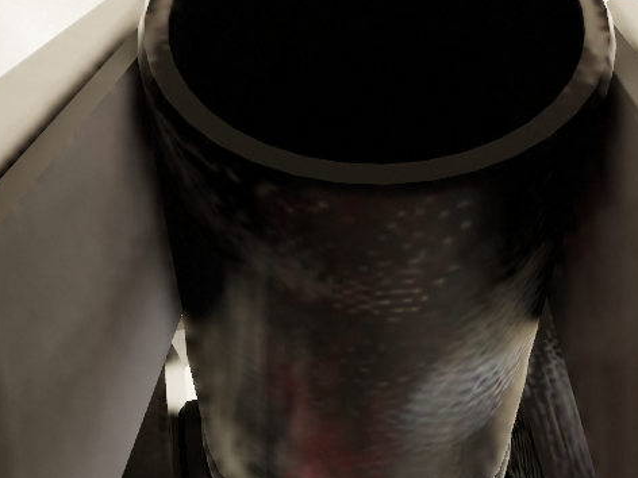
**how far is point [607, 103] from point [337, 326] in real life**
Looks like 1.1 inches.

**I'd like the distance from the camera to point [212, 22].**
It's roughly 3.3 inches from the lens.

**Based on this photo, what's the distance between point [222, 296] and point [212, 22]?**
0.9 inches

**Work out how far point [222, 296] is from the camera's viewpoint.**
Maybe 3.1 inches.

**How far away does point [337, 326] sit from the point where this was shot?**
The depth is 2.9 inches.

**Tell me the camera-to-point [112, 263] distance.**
The camera is 2.7 inches from point [112, 263].

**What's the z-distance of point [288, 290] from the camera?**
The camera is 2.9 inches from point [288, 290].

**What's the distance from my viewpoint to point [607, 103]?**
2.8 inches or so.

